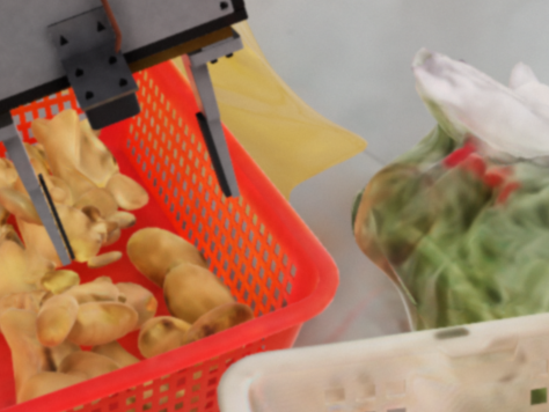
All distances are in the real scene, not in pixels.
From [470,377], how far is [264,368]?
10.6 cm

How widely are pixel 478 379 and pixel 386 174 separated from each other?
22.9 cm

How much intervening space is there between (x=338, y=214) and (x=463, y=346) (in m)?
0.325

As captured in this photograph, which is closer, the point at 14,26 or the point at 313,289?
the point at 14,26

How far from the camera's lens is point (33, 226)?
0.888 m

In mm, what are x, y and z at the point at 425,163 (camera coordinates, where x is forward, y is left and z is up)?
(879, -98, 28)

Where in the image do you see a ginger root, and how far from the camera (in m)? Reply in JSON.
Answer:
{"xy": [74, 316], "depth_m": 0.780}

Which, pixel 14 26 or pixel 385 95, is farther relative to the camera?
pixel 385 95

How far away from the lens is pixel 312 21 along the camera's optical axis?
1157 millimetres

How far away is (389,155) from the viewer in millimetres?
1021

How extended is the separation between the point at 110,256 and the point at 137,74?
0.519ft

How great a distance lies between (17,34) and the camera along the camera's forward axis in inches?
23.81

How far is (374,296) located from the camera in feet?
2.974

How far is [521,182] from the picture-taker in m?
0.843

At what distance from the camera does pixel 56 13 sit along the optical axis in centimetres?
60.6

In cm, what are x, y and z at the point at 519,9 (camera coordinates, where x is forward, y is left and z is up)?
(117.8, -21.4, 17.2)

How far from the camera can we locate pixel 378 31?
1147mm

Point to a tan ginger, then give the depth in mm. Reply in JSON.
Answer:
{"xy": [131, 195], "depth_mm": 917}

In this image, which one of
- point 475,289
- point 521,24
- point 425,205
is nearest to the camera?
point 475,289
